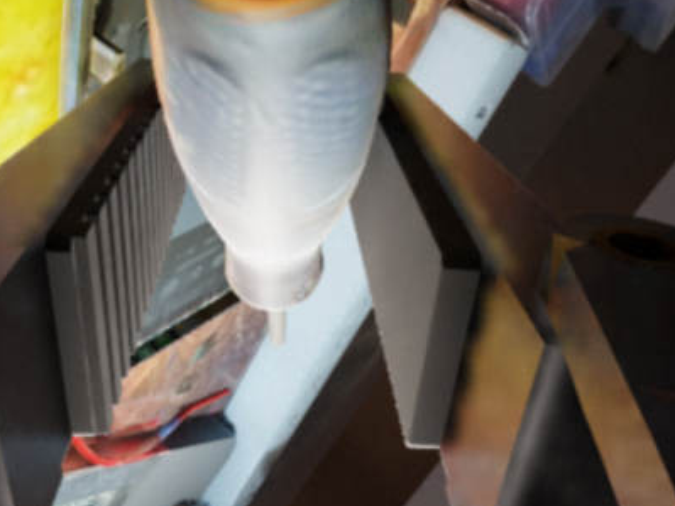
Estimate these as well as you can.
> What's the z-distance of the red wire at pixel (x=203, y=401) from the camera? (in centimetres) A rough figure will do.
33 cm or so.
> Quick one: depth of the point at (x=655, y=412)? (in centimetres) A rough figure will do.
Approximately 3 cm.
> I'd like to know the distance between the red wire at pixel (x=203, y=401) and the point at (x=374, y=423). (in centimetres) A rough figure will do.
52 cm or so.
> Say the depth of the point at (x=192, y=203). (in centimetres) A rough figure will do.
Around 21 cm.
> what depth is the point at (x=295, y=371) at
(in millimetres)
About 346 mm from the camera.
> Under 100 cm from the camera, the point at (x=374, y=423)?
Yes
